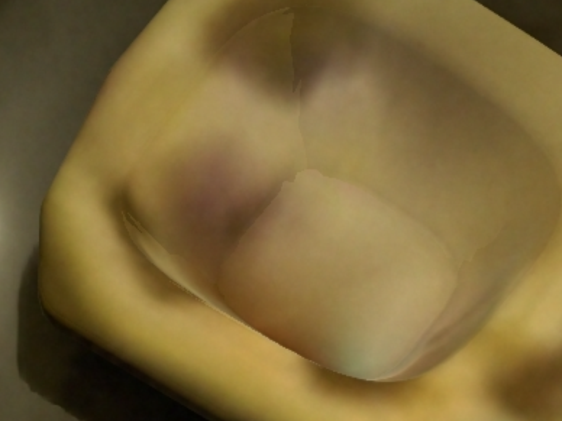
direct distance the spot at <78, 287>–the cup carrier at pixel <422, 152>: 8.8 cm
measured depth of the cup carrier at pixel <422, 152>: 60.0 cm
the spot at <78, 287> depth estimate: 55.6 cm
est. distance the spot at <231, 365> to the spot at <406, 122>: 8.1 cm
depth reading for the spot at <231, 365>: 54.6 cm
